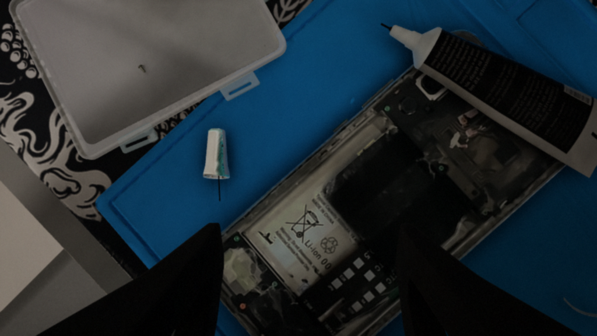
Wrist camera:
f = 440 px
Out of the surface at (x=195, y=288) and the white cap at (x=217, y=171), closest to the camera is the surface at (x=195, y=288).
The vector from the white cap at (x=217, y=171) to the black glue tube at (x=533, y=105) has a length of 5.3 inches.
The distance between the lens and the surface at (x=352, y=206) is 7.4 inches.
Looking through the camera, the black glue tube at (x=533, y=105) is about 7.0 inches away.
The actual distance between the surface at (x=591, y=209) and the surface at (x=13, y=23) is close to 11.3 inches.
In the comparison between the surface at (x=13, y=23) and the surface at (x=34, y=234), the closer to the camera is the surface at (x=13, y=23).
